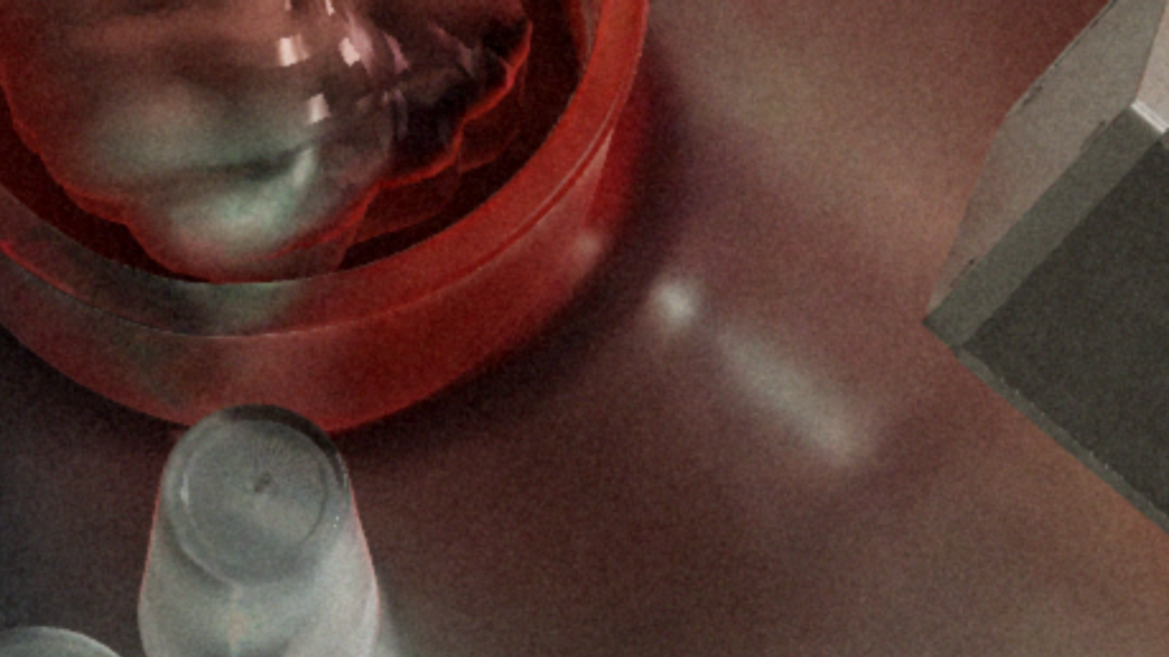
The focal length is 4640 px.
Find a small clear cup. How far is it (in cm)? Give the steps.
Position in the image: (215, 584)
Edge pixels: (145, 566), (371, 566)
Span in pixels = 371 - 145 = 226 px
True span ≈ 4.4 cm
Depth = focal length × true span / span in pixels = 4640 × 4.4 / 226 = 90.3 cm
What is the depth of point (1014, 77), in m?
0.98
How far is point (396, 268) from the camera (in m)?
0.88
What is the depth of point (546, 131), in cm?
96.4
